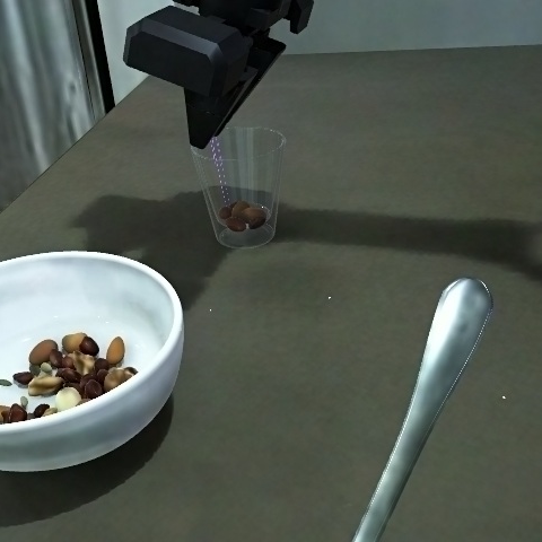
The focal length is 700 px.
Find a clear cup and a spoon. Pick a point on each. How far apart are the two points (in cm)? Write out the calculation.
Clear cup: pixel (244, 166), depth ≈ 52.3 cm
Spoon: pixel (464, 318), depth ≈ 23.0 cm
Difference in the image plane ≈ 11.2 cm
Depth difference = 52.3 - 23.0 = 29.3 cm
Distance = √(difference in the image plane² + depth difference²) = √(11.2² + 29.3²) = 31.4 cm
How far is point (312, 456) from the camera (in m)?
0.372
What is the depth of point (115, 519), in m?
0.348
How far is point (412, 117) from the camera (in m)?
0.808
